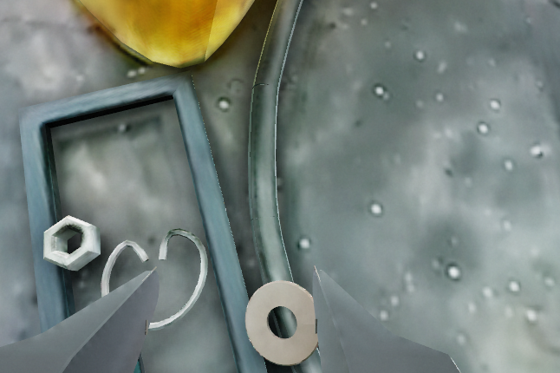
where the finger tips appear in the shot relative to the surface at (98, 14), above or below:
Below
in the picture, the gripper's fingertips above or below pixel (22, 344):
Above
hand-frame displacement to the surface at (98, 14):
Left: 58 mm, up: 67 mm and forward: 83 mm
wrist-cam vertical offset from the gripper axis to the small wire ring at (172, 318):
Down: 28 mm
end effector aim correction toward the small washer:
Right: 5 mm and down: 31 mm
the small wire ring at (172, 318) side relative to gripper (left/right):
Left
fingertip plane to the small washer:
23 mm
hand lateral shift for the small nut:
Left: 46 mm
